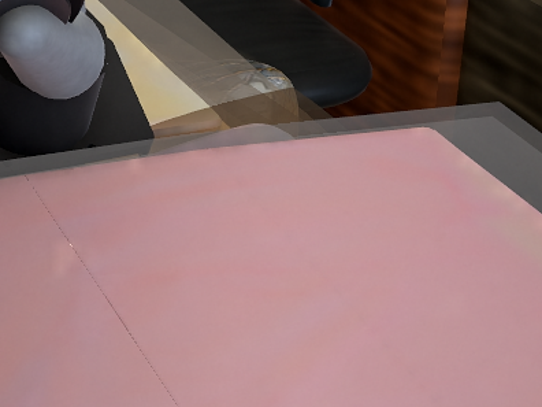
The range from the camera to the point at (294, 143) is 68.7 centimetres.
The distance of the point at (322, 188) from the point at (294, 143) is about 4.2 centimetres.
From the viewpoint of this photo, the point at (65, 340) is 54.1 centimetres away.
